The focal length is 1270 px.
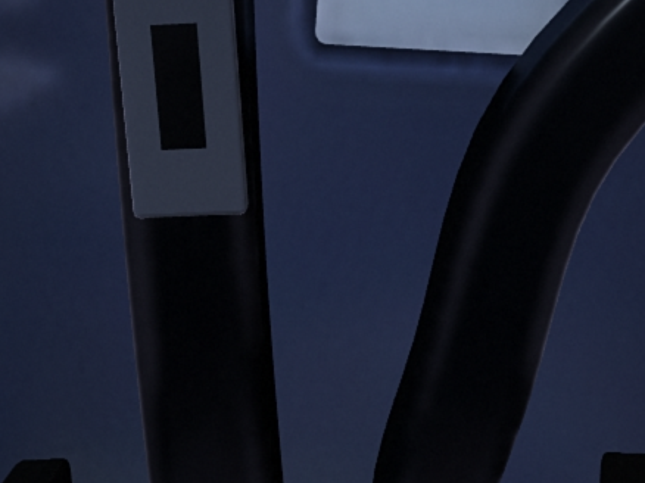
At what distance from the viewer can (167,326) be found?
15.1 centimetres

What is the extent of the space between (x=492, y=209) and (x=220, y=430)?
1.67 inches

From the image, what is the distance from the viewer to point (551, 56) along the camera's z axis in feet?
0.472

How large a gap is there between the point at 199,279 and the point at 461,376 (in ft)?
0.109

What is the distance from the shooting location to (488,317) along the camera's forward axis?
0.491ft

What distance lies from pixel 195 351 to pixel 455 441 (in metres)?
0.033

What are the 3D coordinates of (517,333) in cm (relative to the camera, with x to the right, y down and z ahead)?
(2.3, 1.1, 15.0)

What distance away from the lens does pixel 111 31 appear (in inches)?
5.69

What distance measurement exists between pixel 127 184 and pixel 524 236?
0.047 m

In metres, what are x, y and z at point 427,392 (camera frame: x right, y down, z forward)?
(0.013, 0.018, 0.153)

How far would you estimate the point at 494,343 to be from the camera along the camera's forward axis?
5.92 inches

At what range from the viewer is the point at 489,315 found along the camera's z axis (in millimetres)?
150

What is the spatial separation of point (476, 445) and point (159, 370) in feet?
0.130

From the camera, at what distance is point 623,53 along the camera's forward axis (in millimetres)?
142

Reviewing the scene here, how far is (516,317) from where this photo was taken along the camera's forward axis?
0.150 meters

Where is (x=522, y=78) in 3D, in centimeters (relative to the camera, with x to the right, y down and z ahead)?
(2.3, -1.9, 14.8)

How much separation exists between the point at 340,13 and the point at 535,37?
0.025 metres

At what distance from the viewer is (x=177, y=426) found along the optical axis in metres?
0.154
